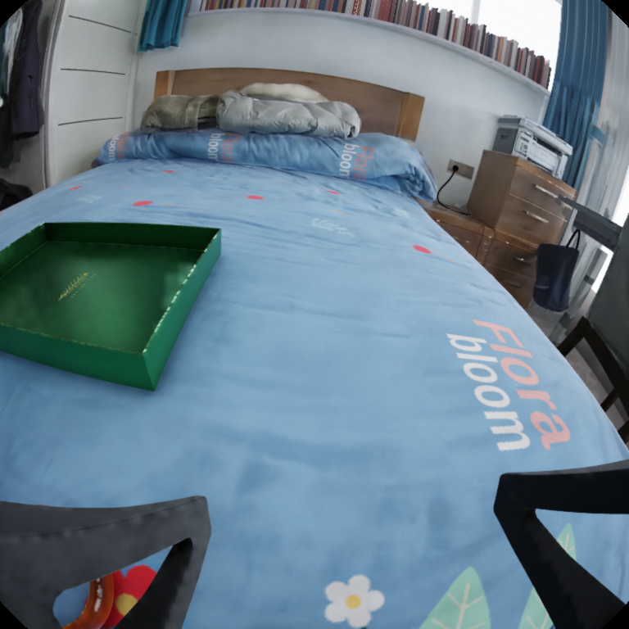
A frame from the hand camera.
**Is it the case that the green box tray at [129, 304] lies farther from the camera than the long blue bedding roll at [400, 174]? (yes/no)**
no

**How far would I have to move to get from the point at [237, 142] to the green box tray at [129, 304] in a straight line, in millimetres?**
1066 millimeters

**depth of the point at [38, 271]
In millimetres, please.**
250 millimeters

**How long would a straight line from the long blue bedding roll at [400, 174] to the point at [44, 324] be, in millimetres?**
1249 millimeters

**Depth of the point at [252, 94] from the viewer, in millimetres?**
1080 millimeters

